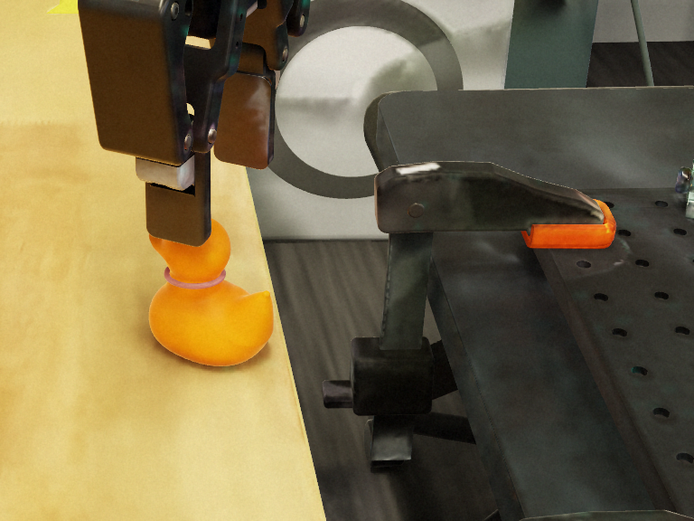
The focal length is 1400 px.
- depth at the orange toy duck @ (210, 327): 499 millimeters
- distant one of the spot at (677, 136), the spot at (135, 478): the spot at (677, 136)
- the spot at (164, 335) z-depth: 506 millimeters
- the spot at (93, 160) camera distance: 650 millimeters
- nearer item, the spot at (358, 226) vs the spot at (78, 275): the spot at (78, 275)
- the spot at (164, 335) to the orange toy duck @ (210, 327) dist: 19 millimeters
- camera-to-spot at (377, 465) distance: 1615 millimeters
